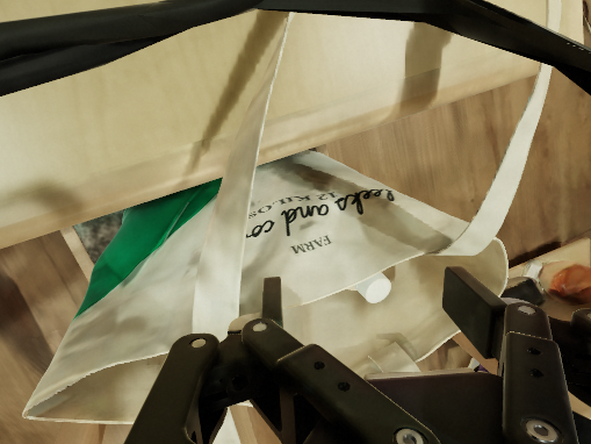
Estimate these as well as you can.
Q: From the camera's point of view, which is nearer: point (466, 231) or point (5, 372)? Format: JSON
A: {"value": "point (466, 231)"}
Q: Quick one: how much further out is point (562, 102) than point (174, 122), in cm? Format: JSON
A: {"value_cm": 101.4}
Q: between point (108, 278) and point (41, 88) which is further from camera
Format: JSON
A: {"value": "point (108, 278)"}
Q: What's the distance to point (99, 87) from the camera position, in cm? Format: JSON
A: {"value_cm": 22.0}
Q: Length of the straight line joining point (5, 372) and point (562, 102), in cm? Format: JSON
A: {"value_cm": 195.6}
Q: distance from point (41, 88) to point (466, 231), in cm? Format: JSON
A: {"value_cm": 28.1}
